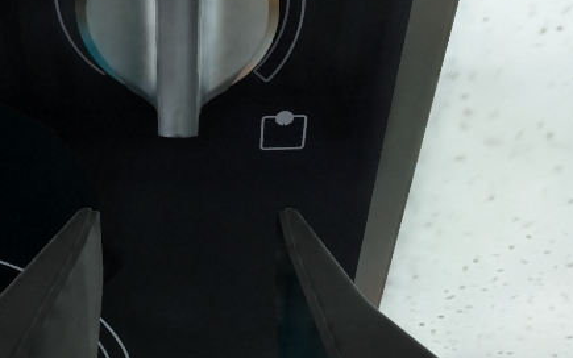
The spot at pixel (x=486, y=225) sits 8.3 in from the camera.
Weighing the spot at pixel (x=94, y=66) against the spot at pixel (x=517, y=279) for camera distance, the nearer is the spot at pixel (x=94, y=66).
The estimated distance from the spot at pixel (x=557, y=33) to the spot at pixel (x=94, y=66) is 4.2 in.
